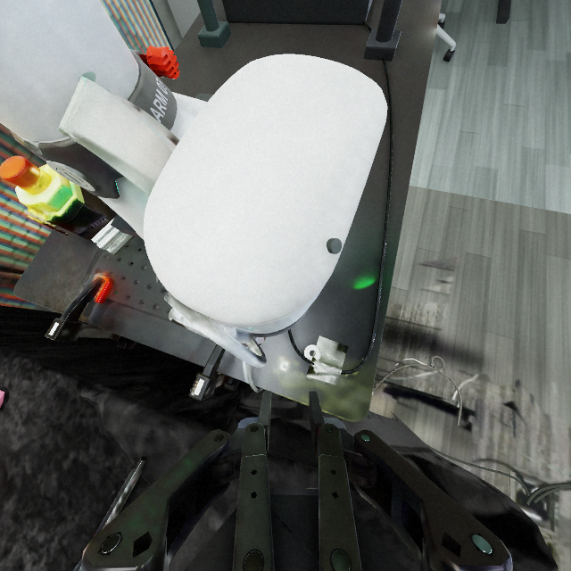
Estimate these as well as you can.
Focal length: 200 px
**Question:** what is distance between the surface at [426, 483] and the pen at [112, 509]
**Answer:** Roughly 0.279 m.

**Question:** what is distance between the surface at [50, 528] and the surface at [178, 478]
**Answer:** Roughly 0.272 m.

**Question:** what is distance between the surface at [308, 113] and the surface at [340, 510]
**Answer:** Roughly 0.152 m.

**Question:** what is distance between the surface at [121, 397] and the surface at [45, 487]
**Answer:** Roughly 0.109 m.

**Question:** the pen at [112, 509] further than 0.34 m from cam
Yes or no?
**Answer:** no

